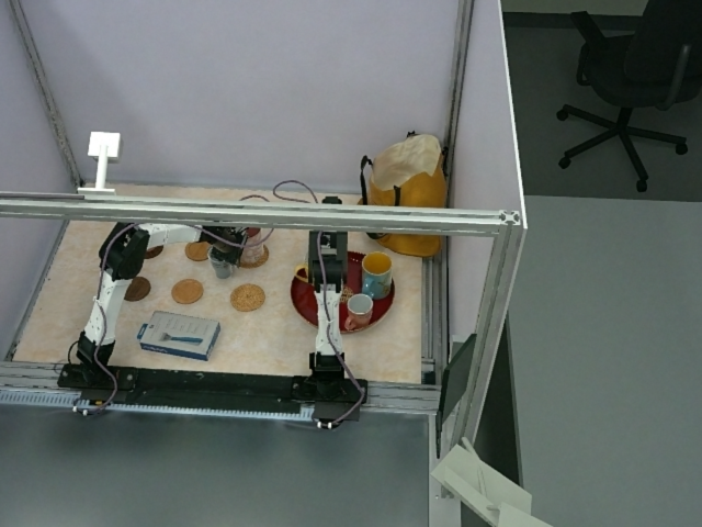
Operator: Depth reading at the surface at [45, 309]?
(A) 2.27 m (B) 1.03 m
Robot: A
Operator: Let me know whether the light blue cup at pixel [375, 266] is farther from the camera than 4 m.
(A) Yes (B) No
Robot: B
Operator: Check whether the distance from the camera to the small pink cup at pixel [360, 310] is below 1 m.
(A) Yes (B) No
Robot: B
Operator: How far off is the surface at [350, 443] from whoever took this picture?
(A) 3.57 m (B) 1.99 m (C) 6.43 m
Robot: B
